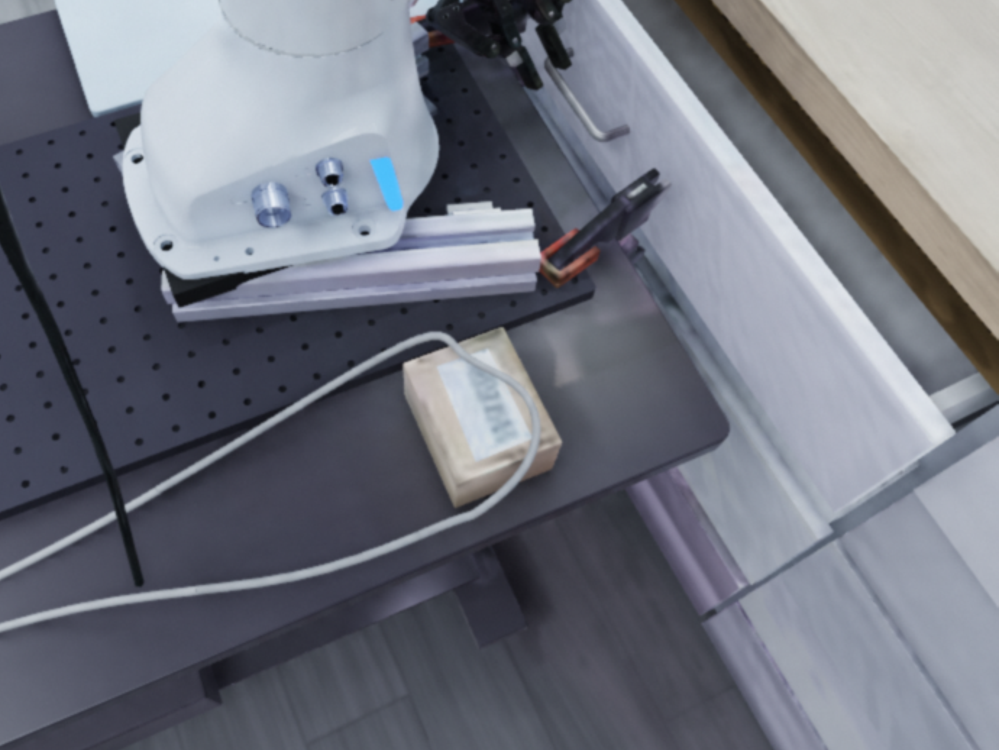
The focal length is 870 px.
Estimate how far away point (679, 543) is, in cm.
110.9
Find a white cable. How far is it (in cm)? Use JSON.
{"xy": [262, 426], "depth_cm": 57.8}
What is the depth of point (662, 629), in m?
1.25
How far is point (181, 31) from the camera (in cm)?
76.1
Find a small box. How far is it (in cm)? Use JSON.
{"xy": [472, 406], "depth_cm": 56.1}
